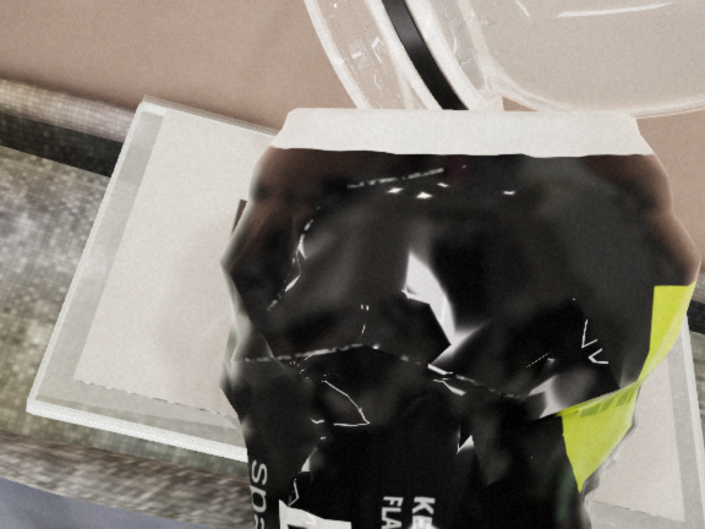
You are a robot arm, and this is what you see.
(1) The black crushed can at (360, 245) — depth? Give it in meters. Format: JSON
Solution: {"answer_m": 0.120}
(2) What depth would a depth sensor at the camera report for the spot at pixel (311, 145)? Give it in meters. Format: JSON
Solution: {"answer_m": 0.127}
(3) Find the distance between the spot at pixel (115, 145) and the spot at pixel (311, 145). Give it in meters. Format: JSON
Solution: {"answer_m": 0.117}
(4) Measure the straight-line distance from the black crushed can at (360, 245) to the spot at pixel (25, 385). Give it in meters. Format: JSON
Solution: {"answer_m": 0.086}
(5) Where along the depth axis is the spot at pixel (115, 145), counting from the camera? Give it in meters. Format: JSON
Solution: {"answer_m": 0.233}
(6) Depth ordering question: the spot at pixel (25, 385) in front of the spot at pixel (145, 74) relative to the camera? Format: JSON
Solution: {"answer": true}
